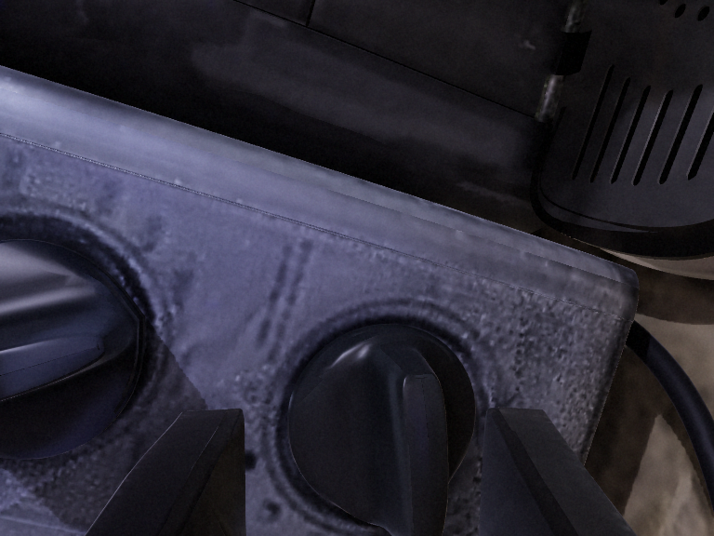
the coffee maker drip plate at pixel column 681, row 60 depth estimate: 156 mm.
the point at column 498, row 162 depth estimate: 201 mm.
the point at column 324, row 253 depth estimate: 113 mm.
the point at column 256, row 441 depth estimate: 115 mm.
